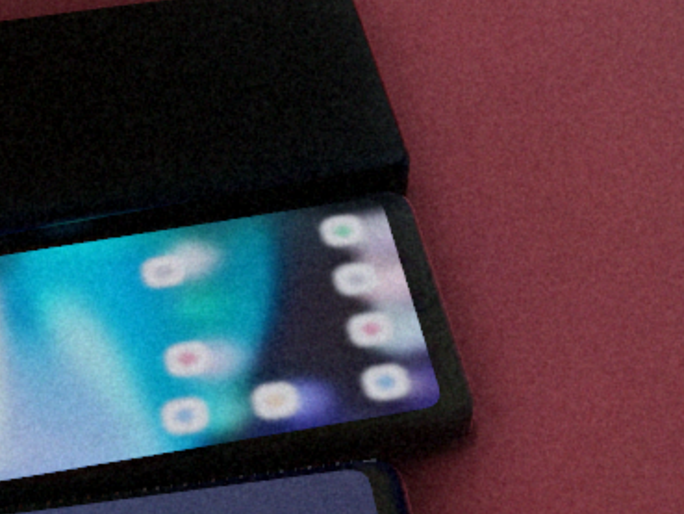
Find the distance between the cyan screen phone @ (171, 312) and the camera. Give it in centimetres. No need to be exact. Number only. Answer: 51
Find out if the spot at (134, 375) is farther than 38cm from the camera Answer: yes
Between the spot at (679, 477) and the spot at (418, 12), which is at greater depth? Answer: spot at (418, 12)
